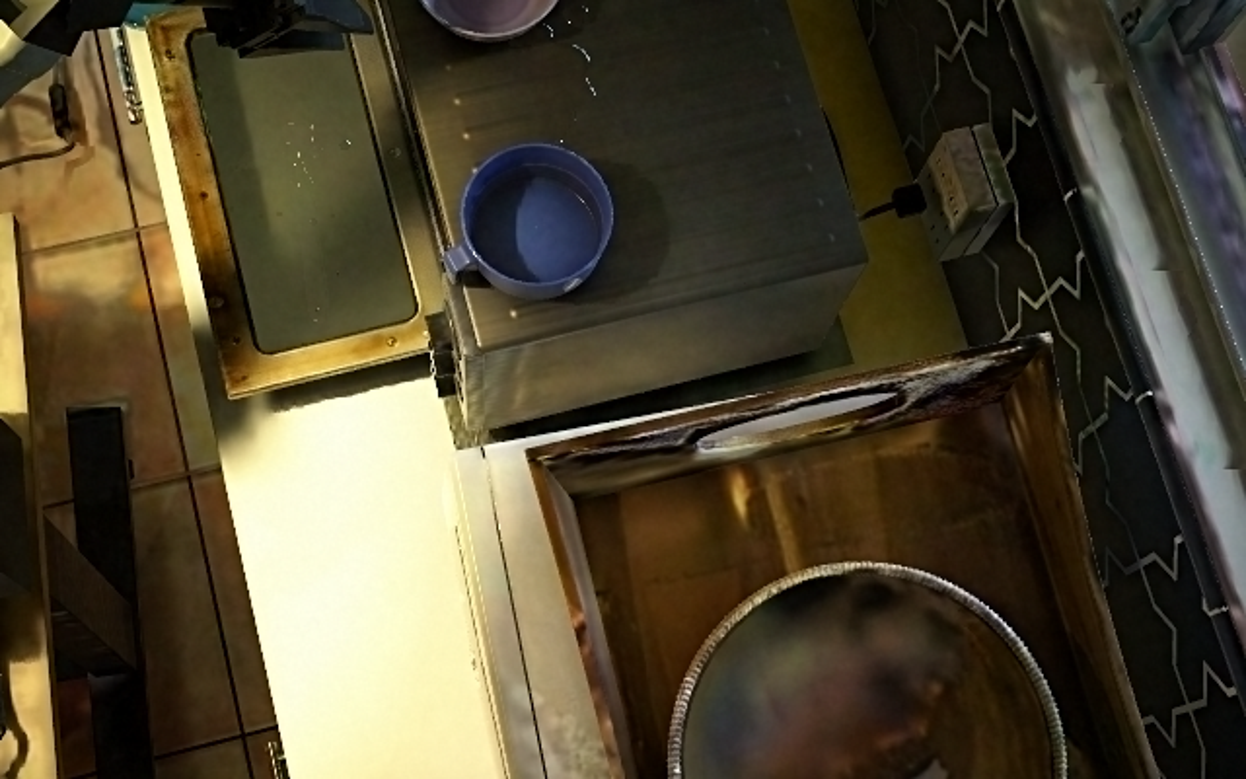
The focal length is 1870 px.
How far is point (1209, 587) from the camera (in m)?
1.250
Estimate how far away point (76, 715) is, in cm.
240.2
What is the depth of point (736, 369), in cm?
161.0
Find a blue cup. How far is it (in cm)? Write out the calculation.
Location: (522, 199)
Opposite edges: (509, 293), (559, 148)
Span in pixels = sqrt((559 - 509)^2 + (293 - 148)^2) = 153 px
Physical span: about 11.0 cm
Distance from the camera = focal length * physical span / span in pixels = 1870 * 11.0 / 153 = 134.4 cm
